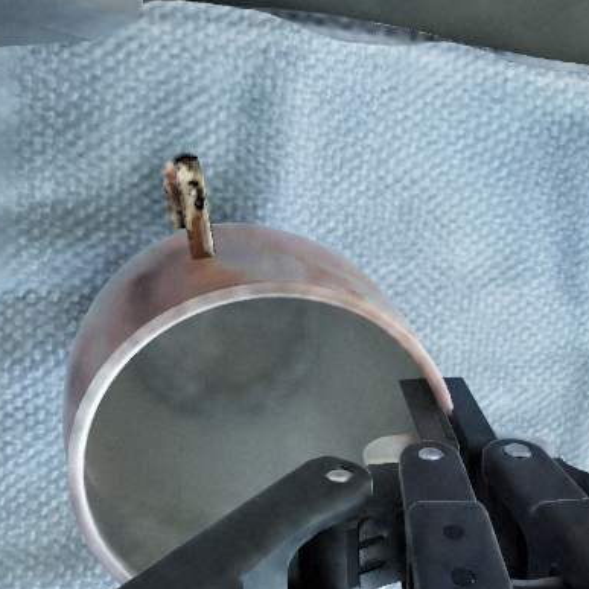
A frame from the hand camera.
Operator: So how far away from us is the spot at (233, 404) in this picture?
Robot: about 24.2 cm
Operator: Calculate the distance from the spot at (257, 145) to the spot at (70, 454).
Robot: about 13.1 cm
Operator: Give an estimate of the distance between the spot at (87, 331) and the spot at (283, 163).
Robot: about 10.5 cm
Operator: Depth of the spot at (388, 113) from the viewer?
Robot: about 23.7 cm
